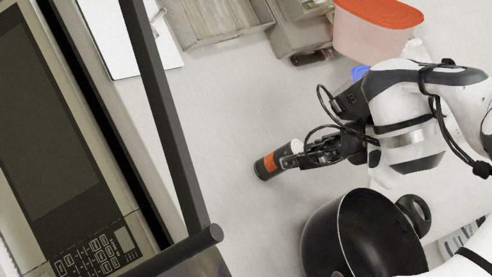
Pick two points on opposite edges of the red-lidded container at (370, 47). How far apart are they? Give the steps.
Physical span ≈ 13.4 cm
Edge pixels: (333, 30), (403, 48)
Span in pixels = √((403 - 333)² + (48 - 30)²) = 72 px
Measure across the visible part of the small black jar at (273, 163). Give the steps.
Physical span ≈ 4.1 cm
Edge pixels: (268, 153), (280, 174)
Span in pixels = √((280 - 268)² + (174 - 153)²) = 24 px
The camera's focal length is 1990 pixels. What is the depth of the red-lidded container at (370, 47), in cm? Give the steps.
Distance = focal length × physical span / span in pixels = 1990 × 13.4 / 72 = 370.4 cm
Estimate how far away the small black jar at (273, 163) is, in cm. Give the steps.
Distance = focal length × physical span / span in pixels = 1990 × 4.1 / 24 = 340.0 cm
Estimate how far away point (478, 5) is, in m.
3.75
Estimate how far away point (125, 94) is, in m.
3.24
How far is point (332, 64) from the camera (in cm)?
375.7
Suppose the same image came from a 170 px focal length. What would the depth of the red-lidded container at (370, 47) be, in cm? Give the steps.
Distance = focal length × physical span / span in pixels = 170 × 13.4 / 72 = 31.6 cm
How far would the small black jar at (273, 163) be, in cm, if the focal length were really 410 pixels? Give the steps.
Distance = focal length × physical span / span in pixels = 410 × 4.1 / 24 = 70.0 cm
